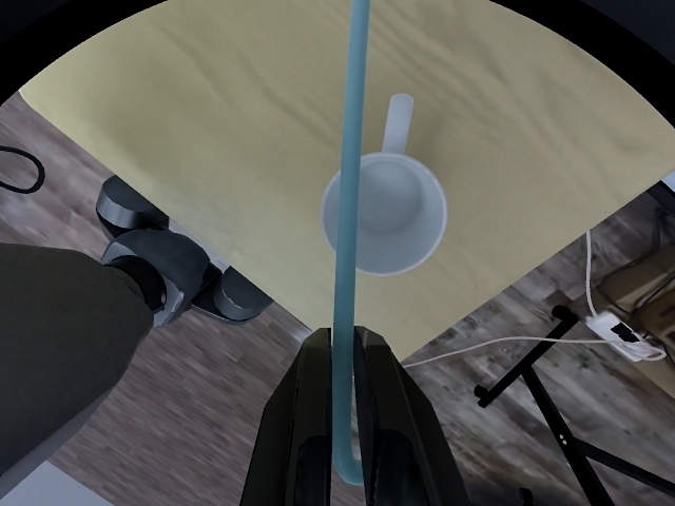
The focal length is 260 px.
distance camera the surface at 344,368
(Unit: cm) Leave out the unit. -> 8.9
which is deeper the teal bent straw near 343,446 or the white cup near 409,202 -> white cup
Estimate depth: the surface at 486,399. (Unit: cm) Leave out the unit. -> 114.9
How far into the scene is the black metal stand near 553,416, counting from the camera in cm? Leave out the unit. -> 84.1
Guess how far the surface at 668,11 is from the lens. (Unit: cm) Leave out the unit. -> 1.1
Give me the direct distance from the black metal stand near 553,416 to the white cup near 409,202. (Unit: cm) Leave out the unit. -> 102.1
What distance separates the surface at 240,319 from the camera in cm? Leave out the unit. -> 43.1
